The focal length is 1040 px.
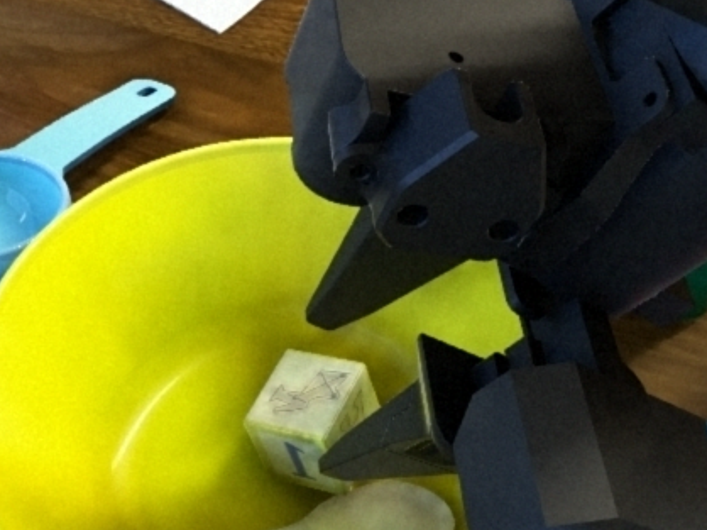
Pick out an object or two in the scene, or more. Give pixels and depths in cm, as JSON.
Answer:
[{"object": "white spoon", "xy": [423, 522], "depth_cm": 32.0}]

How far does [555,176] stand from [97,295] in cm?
17.8

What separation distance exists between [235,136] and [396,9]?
0.776ft

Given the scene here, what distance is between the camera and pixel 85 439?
0.322 meters

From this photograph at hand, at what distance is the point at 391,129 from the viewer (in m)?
0.188

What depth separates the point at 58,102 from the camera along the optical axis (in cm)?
44.2

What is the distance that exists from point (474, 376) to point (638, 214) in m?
0.052

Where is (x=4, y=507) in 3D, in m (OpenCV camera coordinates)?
(-0.089, 0.061, 0.263)

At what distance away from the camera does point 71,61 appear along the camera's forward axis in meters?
0.458

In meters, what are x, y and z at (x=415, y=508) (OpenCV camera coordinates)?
(0.019, 0.076, 0.325)

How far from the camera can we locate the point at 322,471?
0.286 metres

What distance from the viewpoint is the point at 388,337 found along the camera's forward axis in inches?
14.23

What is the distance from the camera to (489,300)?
330mm

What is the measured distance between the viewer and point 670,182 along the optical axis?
0.213 meters
